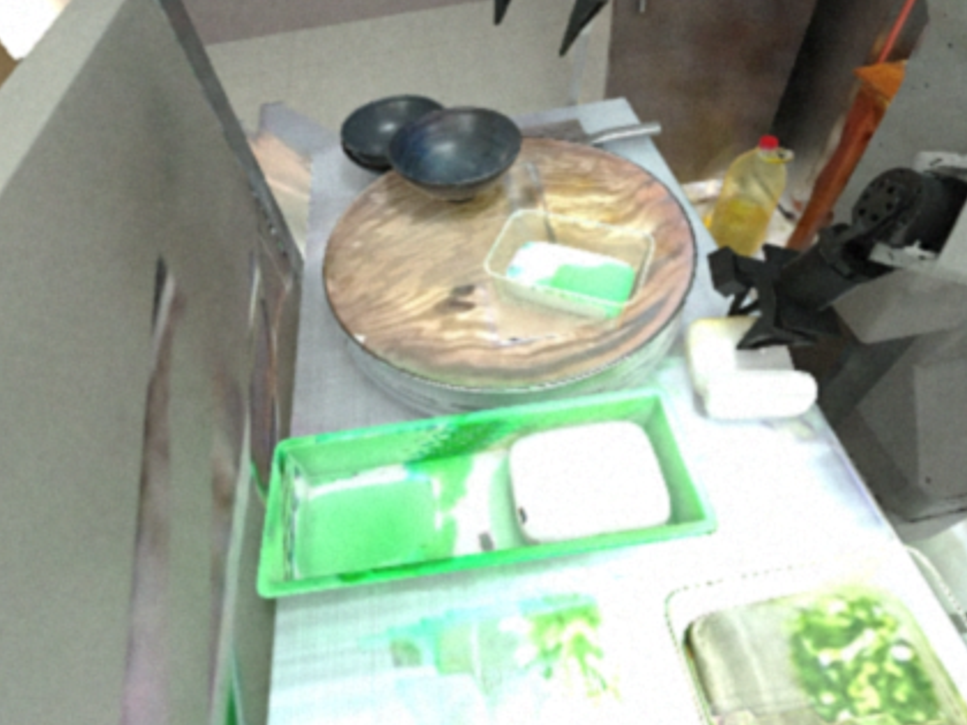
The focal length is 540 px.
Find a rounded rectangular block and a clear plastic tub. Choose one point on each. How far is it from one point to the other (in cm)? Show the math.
Rounded rectangular block: at (721, 387), depth ≈ 58.3 cm
Clear plastic tub: at (521, 291), depth ≈ 59.3 cm
Gap across the image ≈ 24.0 cm
Depth gap = 59.3 - 58.3 = 1.0 cm
Distance = sqrt(gap across the image^2 + depth gap^2) = sqrt(24.0^2 + 1.0^2) = 24.0 cm
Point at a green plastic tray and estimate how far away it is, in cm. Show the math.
Pixel: (394, 500)
Opposite edges: (264, 520), (694, 458)
Span in the image = sqrt((694 - 264)^2 + (520 - 458)^2) = 434 px
Real span ≈ 41.9 cm
Distance from the camera = focal length * real span / span in the image = 540 * 41.9 / 434 = 52.1 cm
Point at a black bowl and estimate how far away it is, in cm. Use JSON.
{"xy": [440, 166], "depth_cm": 78.2}
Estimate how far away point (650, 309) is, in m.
0.607
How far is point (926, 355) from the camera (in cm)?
97.8
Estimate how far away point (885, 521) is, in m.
0.525
